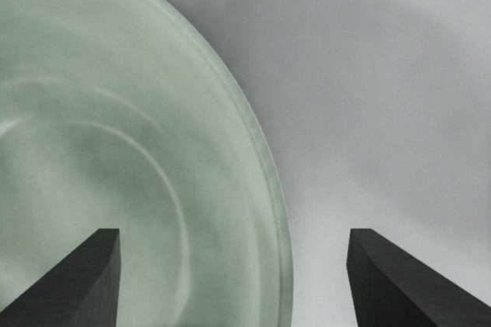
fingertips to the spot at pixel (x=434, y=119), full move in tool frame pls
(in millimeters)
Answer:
right: 52, up: 8, forward: 46
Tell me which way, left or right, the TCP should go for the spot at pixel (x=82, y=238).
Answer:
left
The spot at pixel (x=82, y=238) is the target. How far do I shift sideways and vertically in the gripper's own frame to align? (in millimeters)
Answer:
left: 38, down: 27
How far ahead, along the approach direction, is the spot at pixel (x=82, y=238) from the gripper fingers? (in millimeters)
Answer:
47
